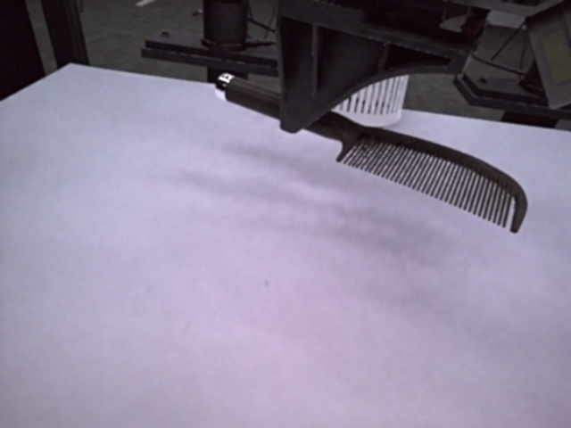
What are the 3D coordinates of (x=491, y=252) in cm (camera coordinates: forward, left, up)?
(26.6, -14.5, -2.7)

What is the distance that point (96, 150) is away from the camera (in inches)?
12.37

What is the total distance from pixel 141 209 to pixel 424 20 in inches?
8.05

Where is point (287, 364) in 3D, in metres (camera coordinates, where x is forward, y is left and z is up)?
(0.182, -0.001, -0.072)

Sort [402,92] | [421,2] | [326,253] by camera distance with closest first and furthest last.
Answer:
[421,2] < [326,253] < [402,92]

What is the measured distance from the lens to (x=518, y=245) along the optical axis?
27.6cm

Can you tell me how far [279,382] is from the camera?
17.4cm

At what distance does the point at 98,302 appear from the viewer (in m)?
0.197

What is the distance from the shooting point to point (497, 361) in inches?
7.71

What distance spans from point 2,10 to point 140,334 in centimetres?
154.6

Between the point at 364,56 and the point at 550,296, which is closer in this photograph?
the point at 364,56

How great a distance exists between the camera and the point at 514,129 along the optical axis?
449mm

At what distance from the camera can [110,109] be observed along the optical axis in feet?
1.232

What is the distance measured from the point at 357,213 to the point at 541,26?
161mm

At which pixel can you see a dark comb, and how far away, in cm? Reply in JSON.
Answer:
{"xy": [335, 126], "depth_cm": 24.4}

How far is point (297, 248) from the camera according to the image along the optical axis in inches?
9.73

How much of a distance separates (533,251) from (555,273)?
0.069ft

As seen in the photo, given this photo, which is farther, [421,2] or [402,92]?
[402,92]
